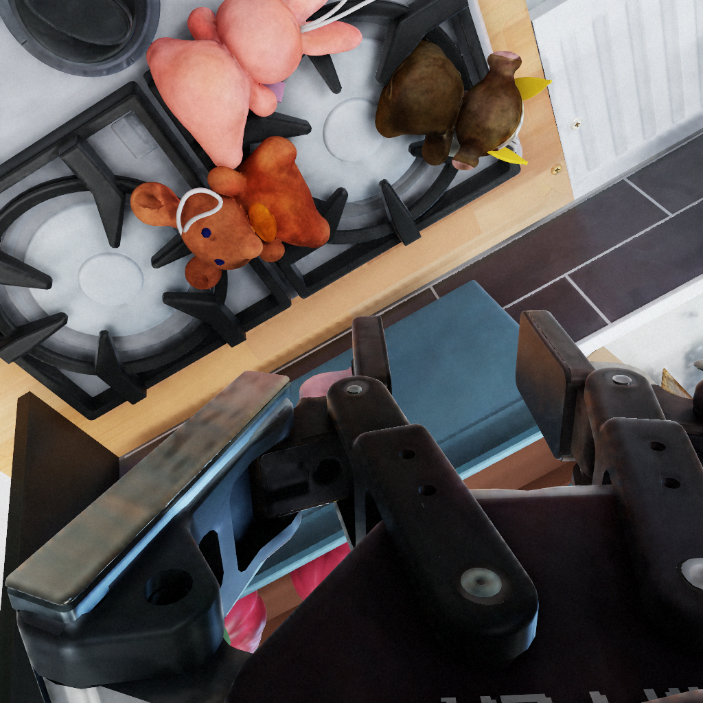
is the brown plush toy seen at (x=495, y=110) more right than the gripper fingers Yes.
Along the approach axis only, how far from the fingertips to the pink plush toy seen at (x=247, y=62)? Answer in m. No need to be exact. Approx. 0.12 meters.
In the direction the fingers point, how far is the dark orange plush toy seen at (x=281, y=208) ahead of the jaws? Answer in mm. Approx. 130 millimeters.
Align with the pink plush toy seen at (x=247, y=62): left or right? Left.
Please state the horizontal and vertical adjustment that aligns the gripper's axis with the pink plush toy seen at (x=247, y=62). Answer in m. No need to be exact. 0.06 meters to the left; 0.06 meters up.
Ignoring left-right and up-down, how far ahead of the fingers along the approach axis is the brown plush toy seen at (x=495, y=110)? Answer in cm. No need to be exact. Approx. 13 centimeters.
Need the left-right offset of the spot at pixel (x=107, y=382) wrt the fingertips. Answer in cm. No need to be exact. 15 centimeters to the left.
